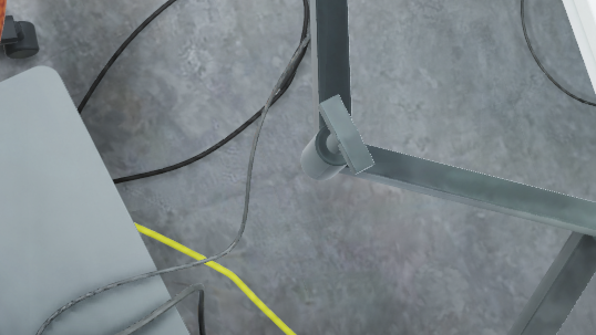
The spot at [11, 249] has a depth from the camera of 70.8 cm.
Relative to the camera, the spot at [132, 281] sits at a depth of 71.2 cm.
The depth of the spot at [389, 280] is 152.4 cm.
